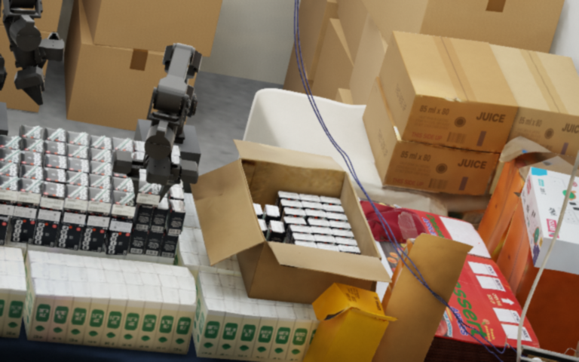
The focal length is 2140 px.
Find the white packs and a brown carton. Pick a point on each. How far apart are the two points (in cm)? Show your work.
White packs: at (110, 289), depth: about 460.3 cm
Brown carton: at (390, 151), depth: about 547.2 cm
Difference across the image: about 71.4 cm
Depth difference = 547.2 - 460.3 = 86.9 cm
Total distance = sqrt(difference across the image^2 + depth difference^2) = sqrt(71.4^2 + 86.9^2) = 112.5 cm
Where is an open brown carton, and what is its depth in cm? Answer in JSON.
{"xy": [280, 263], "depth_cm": 454.6}
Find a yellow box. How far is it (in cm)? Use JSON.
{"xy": [347, 332], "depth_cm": 460.9}
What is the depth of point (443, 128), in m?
5.426
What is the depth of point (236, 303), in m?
4.685
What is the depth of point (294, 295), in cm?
473.4
